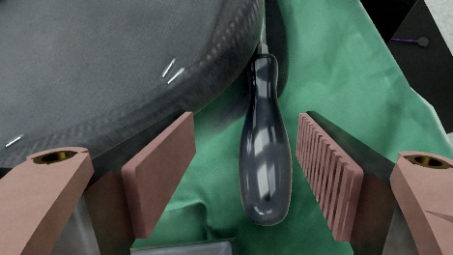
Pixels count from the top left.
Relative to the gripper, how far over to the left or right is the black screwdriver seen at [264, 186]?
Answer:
Estimate: 1.0 cm to the right.
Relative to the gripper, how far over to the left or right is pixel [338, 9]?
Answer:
Estimate: 6.9 cm to the right.
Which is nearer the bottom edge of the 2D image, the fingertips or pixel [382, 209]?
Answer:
Pixel [382, 209] is closer to the bottom edge than the fingertips.
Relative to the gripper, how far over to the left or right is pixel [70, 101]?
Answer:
Estimate: 10.1 cm to the left.
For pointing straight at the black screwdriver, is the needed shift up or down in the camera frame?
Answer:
Move the hand down.
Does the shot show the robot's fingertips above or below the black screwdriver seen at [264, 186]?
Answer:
The robot's fingertips appear above the black screwdriver seen at [264, 186] in the shot.
